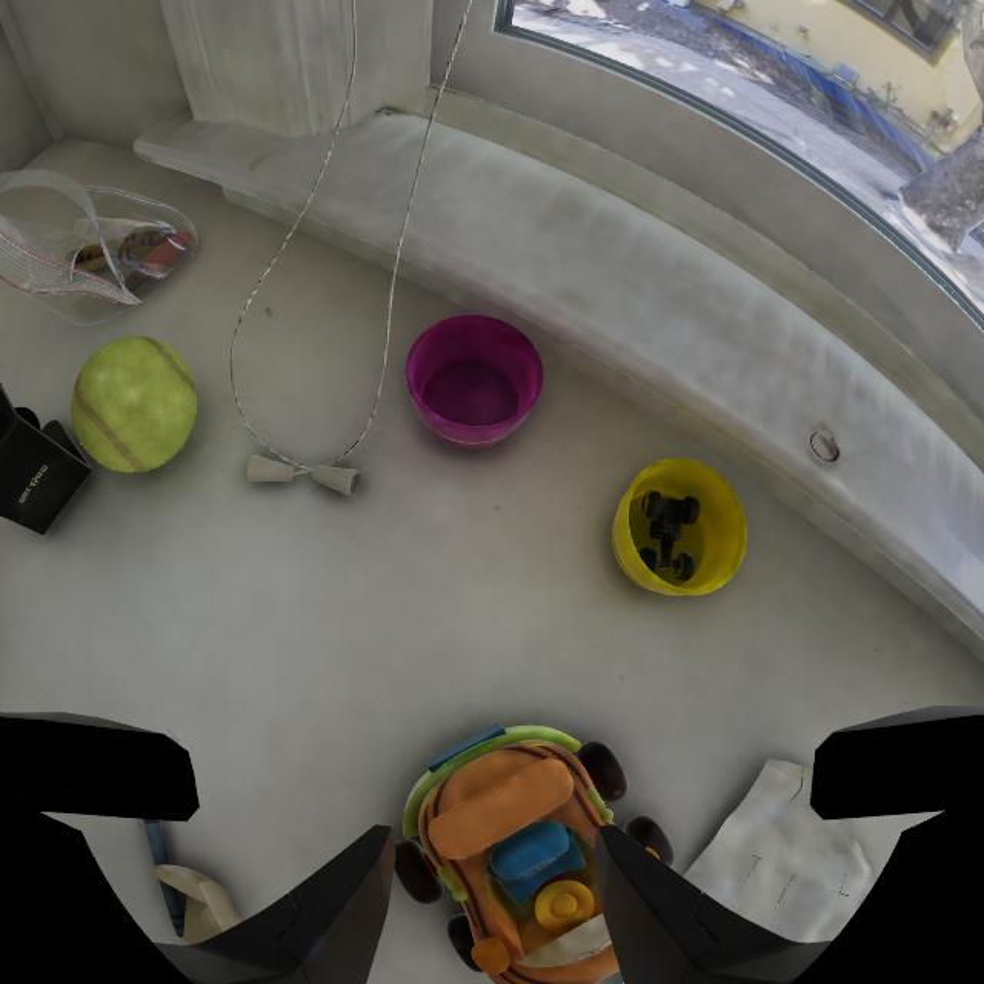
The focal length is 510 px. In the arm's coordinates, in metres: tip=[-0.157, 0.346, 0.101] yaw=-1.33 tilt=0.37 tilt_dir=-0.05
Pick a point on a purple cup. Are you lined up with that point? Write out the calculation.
Purple cup: at (486, 372)
Where the gripper would land: (480, 804)
Gap right in the picture ≈ 0.007 m
Gap up in the picture ≈ 0.180 m
Picture right, in the arm's axes = (cos(yaw), sin(yaw)) = (cos(-1.33), sin(-1.33)) = (0.238, -0.971)
Picture up, in the arm's axes = (-sin(yaw), cos(yaw)) = (0.971, 0.238)
Move = gap right · picture right + gap up · picture up = 0.007 · (0.238, -0.971) + 0.180 · (0.971, 0.238) = (0.176, 0.036) m
Goal = tip + move = (-0.157, 0.346) + (0.176, 0.036) = (0.019, 0.382) m
Length of the move = √(0.176² + 0.036²) = 0.180 m
Lined up (within 0.02 m)? 0.180 ≥ 0.02, so no
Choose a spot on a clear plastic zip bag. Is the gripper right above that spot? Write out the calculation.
Clear plastic zip bag: at (42, 212)
Where the gripper would land: (480, 804)
Gap right in the picture ≈ -0.287 m
Gap up in the picture ≈ 0.279 m
Picture right, in the arm's axes = (cos(yaw), sin(yaw)) = (cos(-1.33), sin(-1.33)) = (0.238, -0.971)
Picture up, in the arm's axes = (-sin(yaw), cos(yaw)) = (0.971, 0.238)
Move = gap right · picture right + gap up · picture up = -0.287 · (0.238, -0.971) + 0.279 · (0.971, 0.238) = (0.203, 0.345) m
Goal = tip + move = (-0.157, 0.346) + (0.203, 0.345) = (0.046, 0.691) m
Length of the move = √(0.203² + 0.345²) = 0.400 m
Lined up (within 0.02 m)? 0.400 ≥ 0.02, so no
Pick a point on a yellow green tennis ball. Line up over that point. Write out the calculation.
Yellow green tennis ball: at (152, 417)
Where the gripper would land: (480, 804)
Gap right in the picture ≈ -0.135 m
Gap up in the picture ≈ 0.131 m
Picture right, in the arm's axes = (cos(yaw), sin(yaw)) = (cos(-1.33), sin(-1.33)) = (0.238, -0.971)
Picture up, in the arm's axes = (-sin(yaw), cos(yaw)) = (0.971, 0.238)
Move = gap right · picture right + gap up · picture up = -0.135 · (0.238, -0.971) + 0.131 · (0.971, 0.238) = (0.095, 0.162) m
Goal = tip + move = (-0.157, 0.346) + (0.095, 0.162) = (-0.062, 0.508) m
Length of the move = √(0.095² + 0.162²) = 0.188 m
Already lined up (within 0.02 m)? 0.188 ≥ 0.02, so no
